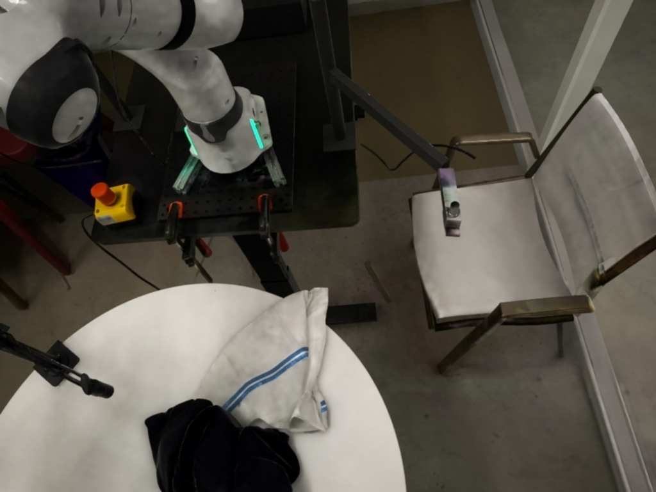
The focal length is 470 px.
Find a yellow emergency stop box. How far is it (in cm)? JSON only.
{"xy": [125, 211], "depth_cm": 100.6}
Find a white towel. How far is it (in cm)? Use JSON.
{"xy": [270, 344], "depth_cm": 100.3}
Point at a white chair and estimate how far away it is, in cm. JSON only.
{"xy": [621, 212], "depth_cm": 108.0}
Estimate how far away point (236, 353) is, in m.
1.01
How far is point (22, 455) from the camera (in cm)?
98.2
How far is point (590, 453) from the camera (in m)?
1.46
